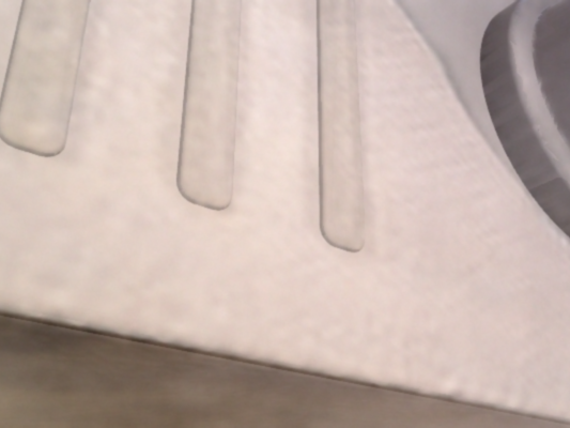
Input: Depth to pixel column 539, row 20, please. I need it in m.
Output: approx. 0.120 m
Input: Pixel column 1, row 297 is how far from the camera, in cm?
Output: approx. 6.1 cm
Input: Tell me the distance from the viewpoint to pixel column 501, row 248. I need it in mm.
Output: approx. 104 mm
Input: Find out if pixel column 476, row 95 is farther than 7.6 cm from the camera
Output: yep
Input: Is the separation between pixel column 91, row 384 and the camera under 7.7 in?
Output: yep
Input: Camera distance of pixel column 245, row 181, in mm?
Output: approx. 81 mm
